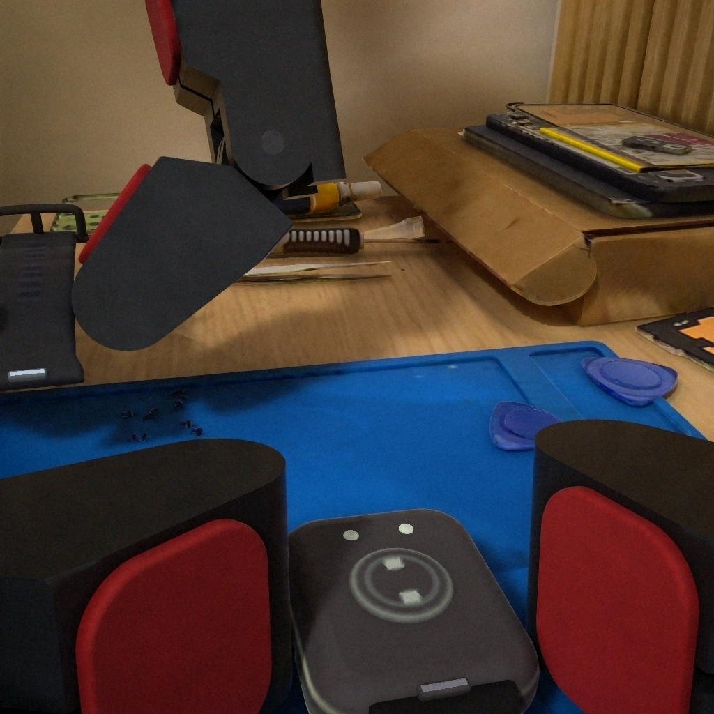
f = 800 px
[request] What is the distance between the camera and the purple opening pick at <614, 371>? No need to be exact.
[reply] It's 26 centimetres away.
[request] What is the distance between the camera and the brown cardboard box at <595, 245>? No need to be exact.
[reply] It's 28 centimetres away.
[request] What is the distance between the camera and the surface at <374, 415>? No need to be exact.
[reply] It's 24 centimetres away.
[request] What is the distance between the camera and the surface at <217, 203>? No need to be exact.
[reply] It's 20 centimetres away.
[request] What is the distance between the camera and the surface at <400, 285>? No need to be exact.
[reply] It's 34 centimetres away.
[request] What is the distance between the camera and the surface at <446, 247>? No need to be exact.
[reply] It's 38 centimetres away.
